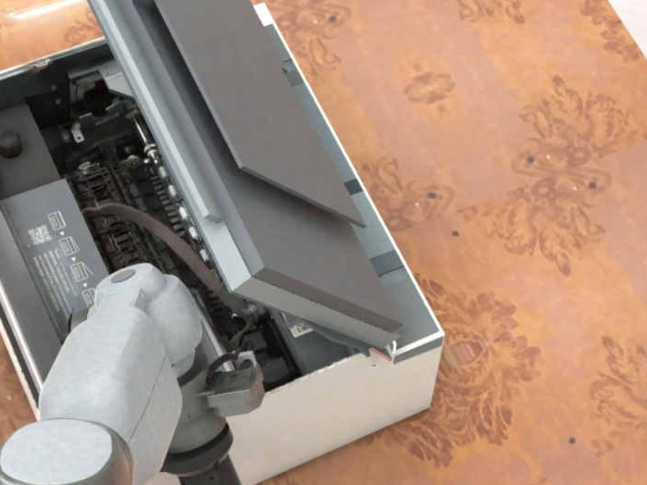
<question>Which has the lower depth value, the spot at (640,114) or the spot at (323,186)?</question>
<answer>the spot at (323,186)</answer>
<question>What distance separates the spot at (353,456) from the camera?</question>
<answer>around 203 cm</answer>
<question>What's the depth to the spot at (385,404)?</question>
<answer>around 199 cm</answer>
<question>How far from the camera would you say the spot at (332,217) is?</question>
<answer>around 187 cm</answer>
